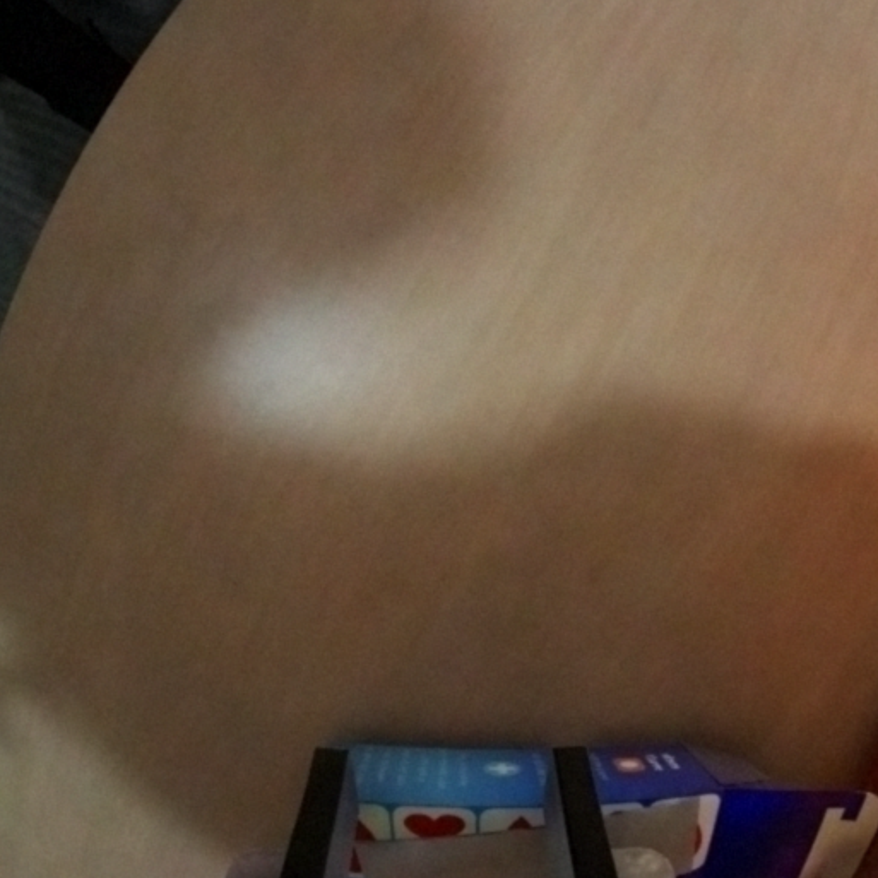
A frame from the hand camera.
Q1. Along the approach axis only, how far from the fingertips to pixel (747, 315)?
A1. 49 mm.

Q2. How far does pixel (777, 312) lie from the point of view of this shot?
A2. 138 mm.

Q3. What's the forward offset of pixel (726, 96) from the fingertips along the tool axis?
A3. 59 mm.

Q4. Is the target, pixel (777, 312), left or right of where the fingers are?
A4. Right.

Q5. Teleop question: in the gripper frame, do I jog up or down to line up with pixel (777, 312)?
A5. Up.

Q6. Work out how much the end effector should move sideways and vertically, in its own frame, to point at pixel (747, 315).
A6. Right 77 mm and up 99 mm.

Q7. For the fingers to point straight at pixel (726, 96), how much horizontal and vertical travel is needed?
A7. Right 76 mm and up 162 mm.

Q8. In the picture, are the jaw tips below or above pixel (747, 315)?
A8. Below.

